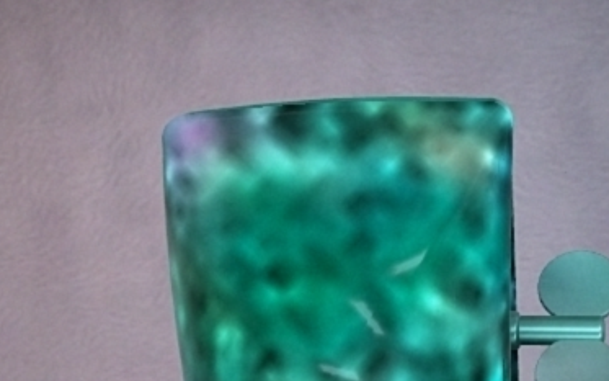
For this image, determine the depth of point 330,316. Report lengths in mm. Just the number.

131

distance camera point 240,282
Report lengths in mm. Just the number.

134

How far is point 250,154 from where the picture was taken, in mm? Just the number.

138

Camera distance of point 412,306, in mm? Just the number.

131

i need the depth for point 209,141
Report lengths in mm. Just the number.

140

